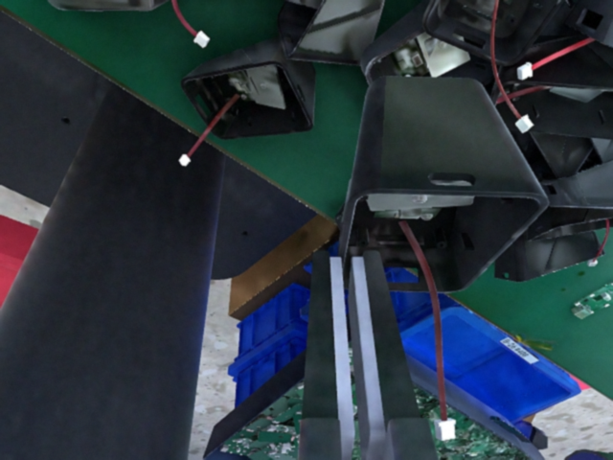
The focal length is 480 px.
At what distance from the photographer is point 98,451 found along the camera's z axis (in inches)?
10.71

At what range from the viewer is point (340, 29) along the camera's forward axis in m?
0.209

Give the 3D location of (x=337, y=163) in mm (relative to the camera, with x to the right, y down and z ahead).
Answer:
(20, -42, 308)

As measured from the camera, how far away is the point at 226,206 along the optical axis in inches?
31.00

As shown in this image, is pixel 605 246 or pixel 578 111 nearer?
pixel 578 111

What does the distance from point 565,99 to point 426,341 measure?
2.490ft

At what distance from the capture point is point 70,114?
0.656m

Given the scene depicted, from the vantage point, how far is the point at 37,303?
330 mm

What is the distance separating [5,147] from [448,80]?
74.0cm

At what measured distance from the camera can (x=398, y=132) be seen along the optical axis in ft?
0.347

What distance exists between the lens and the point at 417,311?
2.234ft

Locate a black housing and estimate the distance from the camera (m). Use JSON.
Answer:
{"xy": [589, 14], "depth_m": 0.203}

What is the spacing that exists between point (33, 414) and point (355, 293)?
24.7cm

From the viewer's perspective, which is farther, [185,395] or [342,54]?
[185,395]

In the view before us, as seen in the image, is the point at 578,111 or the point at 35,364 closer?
the point at 578,111

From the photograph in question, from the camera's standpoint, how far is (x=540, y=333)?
46.3 centimetres

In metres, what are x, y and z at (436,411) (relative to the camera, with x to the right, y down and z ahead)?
(0.195, 0.273, 0.725)

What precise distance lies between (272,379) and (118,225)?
42.9cm
